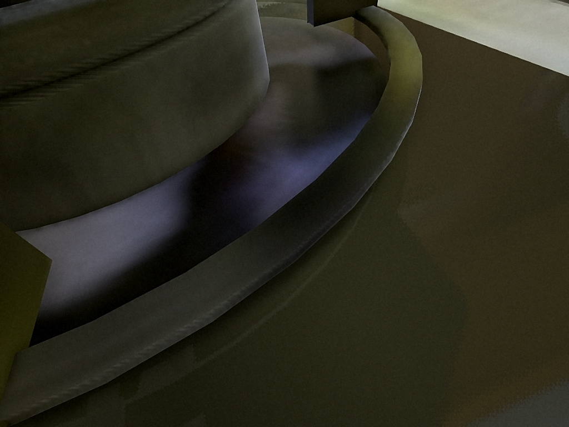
the spot at column 314, row 55 depth (from camera)	12.4 cm.
distance between the spot at column 258, row 24 and the spot at column 5, row 378	10.4 cm.
true distance the spot at column 458, row 202 to the spot at column 10, row 11	10.1 cm.
the spot at column 5, row 378 depth value	3.9 cm.
the spot at column 89, row 367/the spot at column 258, row 24 closer to camera	The spot at column 89, row 367.
the spot at column 10, row 11 depth	6.3 cm.
far object the spot at column 458, row 202 vs the spot at column 271, row 117	The spot at column 271, row 117.
